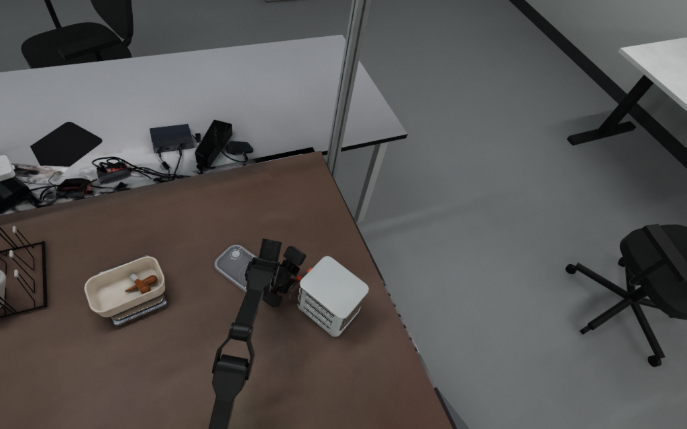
range to the dark grey flat box @ x=159, y=140: 1.65 meters
dist the surface at x=271, y=427 to the beige rectangular container @ x=114, y=283: 0.62 meters
depth to the big adapter @ x=208, y=145: 1.63 meters
the beige rectangular container @ x=114, y=283 camera depth: 1.28 meters
lens-to-surface at x=225, y=232 distance: 1.48 meters
camera depth of the orange-brown branching toy @ x=145, y=287: 1.26 meters
Distance (the big adapter @ x=208, y=145, the black wire cup rack @ x=25, y=267): 0.70 meters
the orange-brown branching toy @ x=145, y=287 → the surface at x=282, y=191 length: 0.58 meters
